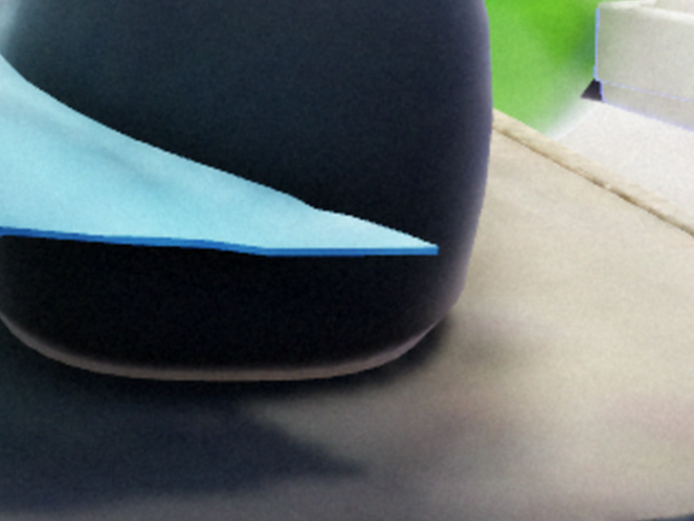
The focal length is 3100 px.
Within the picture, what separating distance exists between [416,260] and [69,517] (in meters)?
0.058

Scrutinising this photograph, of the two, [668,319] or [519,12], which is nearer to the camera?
[668,319]

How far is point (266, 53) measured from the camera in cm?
33.4

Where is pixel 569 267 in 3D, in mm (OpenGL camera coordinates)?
(28, -1, -392)

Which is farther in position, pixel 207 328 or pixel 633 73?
pixel 633 73

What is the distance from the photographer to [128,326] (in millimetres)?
334

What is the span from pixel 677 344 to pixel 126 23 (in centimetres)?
8.0

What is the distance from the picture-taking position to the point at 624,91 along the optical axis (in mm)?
511

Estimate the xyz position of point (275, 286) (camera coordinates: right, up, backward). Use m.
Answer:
(-0.008, -0.003, -0.335)

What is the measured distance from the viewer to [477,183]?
14.05 inches

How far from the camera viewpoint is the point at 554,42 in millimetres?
511

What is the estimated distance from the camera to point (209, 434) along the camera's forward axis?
1.076ft

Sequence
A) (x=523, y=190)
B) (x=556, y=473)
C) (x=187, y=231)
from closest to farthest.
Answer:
(x=187, y=231) → (x=556, y=473) → (x=523, y=190)

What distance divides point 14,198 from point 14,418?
36mm

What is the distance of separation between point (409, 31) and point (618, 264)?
2.49 inches

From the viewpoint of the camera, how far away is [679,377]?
0.357 meters

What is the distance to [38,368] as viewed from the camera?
34.2cm

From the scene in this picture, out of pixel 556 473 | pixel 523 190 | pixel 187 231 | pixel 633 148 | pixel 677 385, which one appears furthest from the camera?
pixel 633 148

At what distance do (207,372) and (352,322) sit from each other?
1.7 centimetres

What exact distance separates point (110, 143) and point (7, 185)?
0.072 ft

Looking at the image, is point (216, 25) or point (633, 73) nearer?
point (216, 25)

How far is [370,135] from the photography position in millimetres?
338

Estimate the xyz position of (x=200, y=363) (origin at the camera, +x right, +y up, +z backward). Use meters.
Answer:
(-0.016, -0.011, -0.338)
